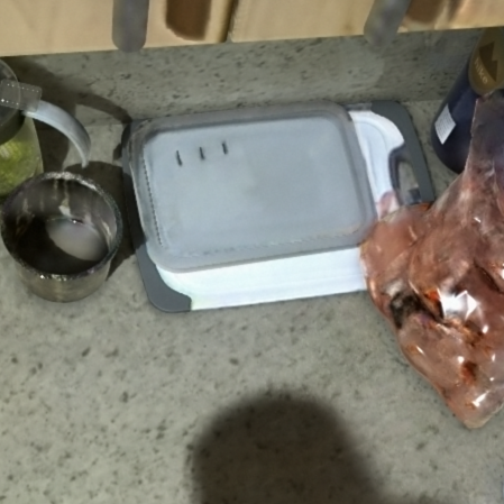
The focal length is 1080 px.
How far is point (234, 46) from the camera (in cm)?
97.8
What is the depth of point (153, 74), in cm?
99.7
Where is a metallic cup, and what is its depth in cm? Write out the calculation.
Pixel: (84, 221)
Opposite edges: (39, 174), (90, 294)
Size in the image = √((90 - 39)² + (294 - 174)²) = 130 px
True size ≈ 11.9 cm
Depth = focal length · true size / size in the image = 1080 · 11.9 / 130 = 98.9 cm
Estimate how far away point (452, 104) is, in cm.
104.9
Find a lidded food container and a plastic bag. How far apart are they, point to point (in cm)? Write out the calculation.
Lidded food container: at (247, 175), depth ≈ 106.5 cm
Plastic bag: at (475, 314), depth ≈ 99.5 cm
Offset in the image plane ≈ 25.5 cm
Depth offset = 106.5 - 99.5 = 7.0 cm
Total distance = √(offset in the image plane² + depth offset²) = √(25.5² + 7.0²) = 26.4 cm
